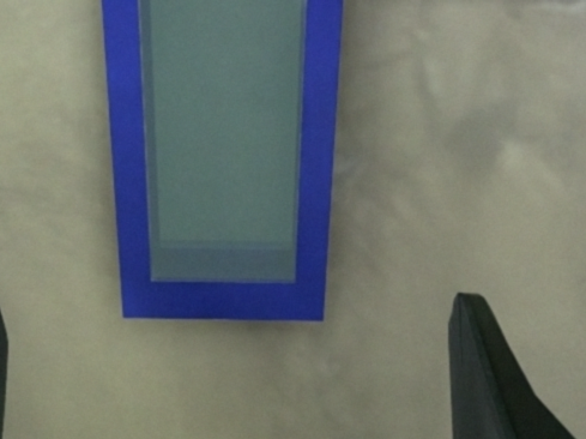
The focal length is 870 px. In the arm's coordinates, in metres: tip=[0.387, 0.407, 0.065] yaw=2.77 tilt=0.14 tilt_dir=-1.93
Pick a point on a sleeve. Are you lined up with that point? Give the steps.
Sleeve: at (223, 167)
Spot straight below the gripper: (233, 272)
Error right in the picture ≈ -0.002 m
Error up in the picture ≈ 0.025 m
Picture right, in the arm's axes = (cos(yaw), sin(yaw)) = (cos(2.77), sin(2.77)) = (-0.932, 0.363)
Picture up, in the arm's axes = (-sin(yaw), cos(yaw)) = (-0.363, -0.932)
Move = error right × picture right + error up × picture up = -0.002 × (-0.932, 0.363) + 0.025 × (-0.363, -0.932) = (-0.007, -0.024) m
Target = tip + move = (0.387, 0.407) + (-0.007, -0.024) = (0.380, 0.383) m
Length of the move = √((-0.007)² + (-0.024)²) = 0.025 m
Lined up (within 0.02 m)? 0.025 ≥ 0.02, so no
